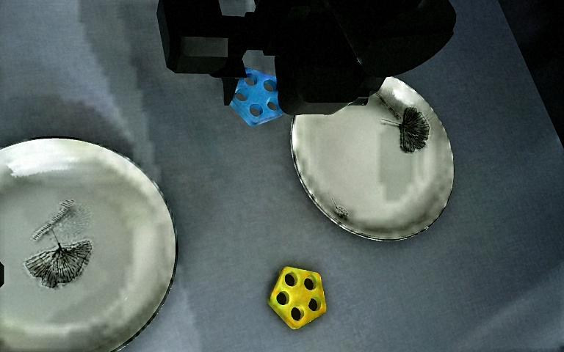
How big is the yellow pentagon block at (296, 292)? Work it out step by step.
Real size ≈ 5.2 cm
Edges: (278, 272), (318, 316)
Size in pixels = √((318 - 278)² + (316 - 272)²) = 59 px
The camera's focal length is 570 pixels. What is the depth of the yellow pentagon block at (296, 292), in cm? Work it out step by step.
Depth = focal length · real size / size in pixels = 570 · 5.2 / 59 = 50.2 cm
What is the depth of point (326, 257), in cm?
52.7
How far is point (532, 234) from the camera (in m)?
0.623
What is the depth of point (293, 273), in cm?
50.4
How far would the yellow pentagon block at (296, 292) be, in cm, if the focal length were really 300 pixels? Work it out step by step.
Depth = focal length · real size / size in pixels = 300 · 5.2 / 59 = 26.4 cm
